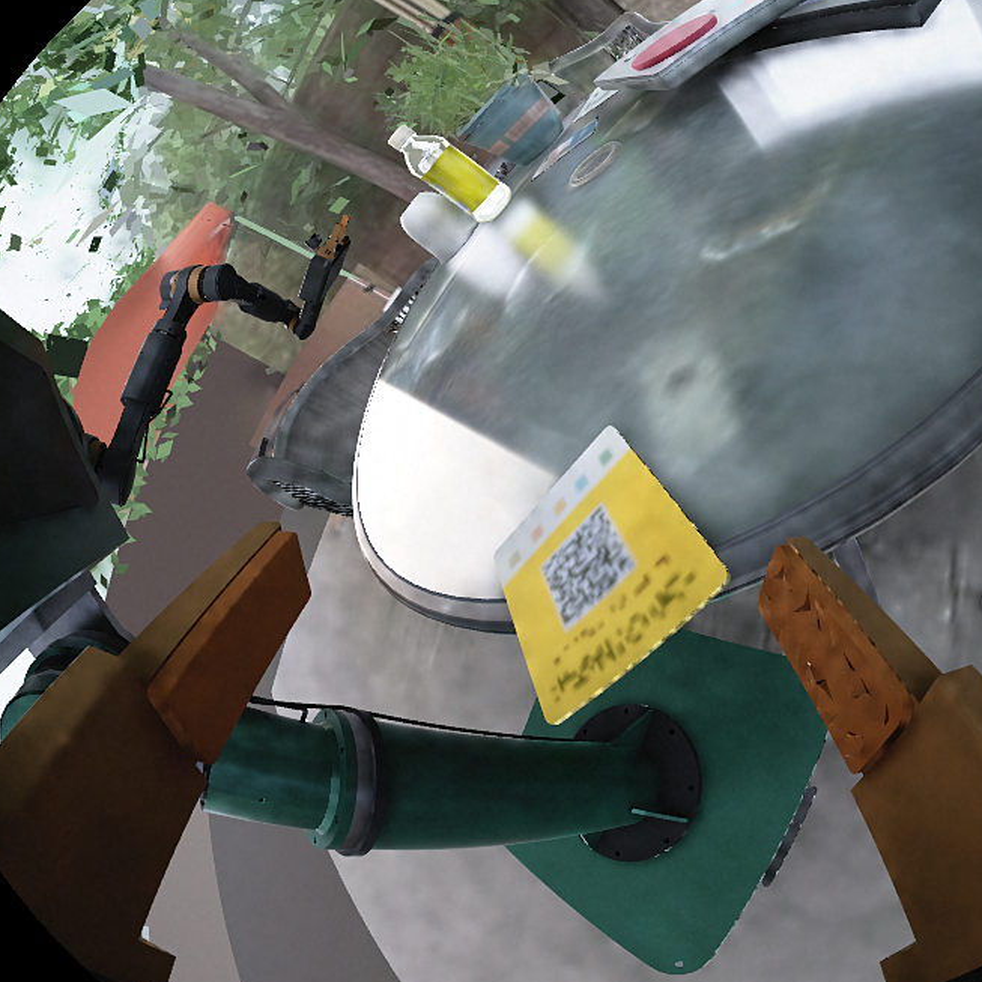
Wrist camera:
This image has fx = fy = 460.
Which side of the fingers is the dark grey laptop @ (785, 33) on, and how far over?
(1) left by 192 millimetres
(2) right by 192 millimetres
2
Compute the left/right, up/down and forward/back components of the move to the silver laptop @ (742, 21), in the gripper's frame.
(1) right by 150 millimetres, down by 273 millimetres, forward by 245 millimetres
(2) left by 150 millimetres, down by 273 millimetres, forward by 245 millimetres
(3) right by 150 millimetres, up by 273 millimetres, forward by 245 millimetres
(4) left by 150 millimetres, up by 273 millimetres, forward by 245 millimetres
3
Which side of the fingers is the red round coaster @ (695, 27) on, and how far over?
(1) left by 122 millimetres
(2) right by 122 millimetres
2
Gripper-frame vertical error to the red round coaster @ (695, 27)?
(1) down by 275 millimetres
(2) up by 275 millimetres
2
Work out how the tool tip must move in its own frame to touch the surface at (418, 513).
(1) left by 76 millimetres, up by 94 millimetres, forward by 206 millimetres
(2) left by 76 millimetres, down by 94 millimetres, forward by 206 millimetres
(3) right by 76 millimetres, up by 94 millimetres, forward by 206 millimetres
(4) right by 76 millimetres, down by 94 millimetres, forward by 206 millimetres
2
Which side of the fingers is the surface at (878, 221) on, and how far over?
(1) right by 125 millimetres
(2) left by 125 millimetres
1
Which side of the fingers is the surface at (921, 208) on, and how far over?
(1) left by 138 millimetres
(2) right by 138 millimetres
2
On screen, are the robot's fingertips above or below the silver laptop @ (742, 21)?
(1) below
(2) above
1
